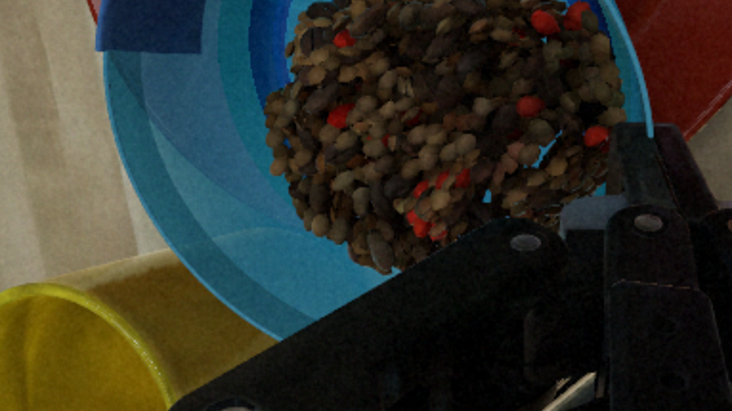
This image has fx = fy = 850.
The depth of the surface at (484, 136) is 19.6 cm.
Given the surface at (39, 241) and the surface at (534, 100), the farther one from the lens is the surface at (39, 241).
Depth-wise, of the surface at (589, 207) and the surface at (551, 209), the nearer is the surface at (589, 207).
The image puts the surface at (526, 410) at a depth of 12.0 cm.
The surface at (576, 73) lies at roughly 18.3 cm from the camera.
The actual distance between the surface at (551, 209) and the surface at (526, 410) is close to 7.3 cm.
